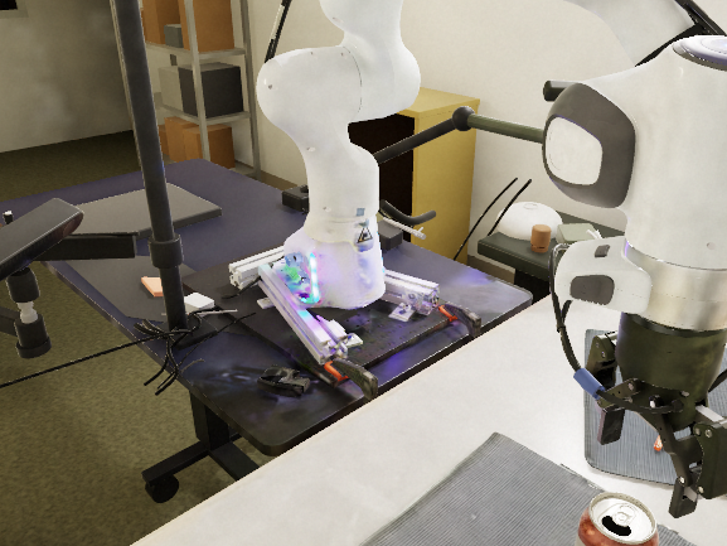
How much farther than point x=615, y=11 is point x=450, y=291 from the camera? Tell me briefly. Around 0.65 m, I think.
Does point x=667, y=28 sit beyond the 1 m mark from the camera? no
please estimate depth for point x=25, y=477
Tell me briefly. Roughly 1.80 m.
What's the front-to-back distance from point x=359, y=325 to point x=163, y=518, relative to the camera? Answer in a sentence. It's 0.59 m deeper.
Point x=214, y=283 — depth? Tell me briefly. Approximately 1.22 m.
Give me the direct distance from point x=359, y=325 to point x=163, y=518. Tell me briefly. Estimated: 0.94 m.
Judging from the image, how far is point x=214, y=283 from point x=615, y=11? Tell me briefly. Roughly 0.86 m in a straight line.
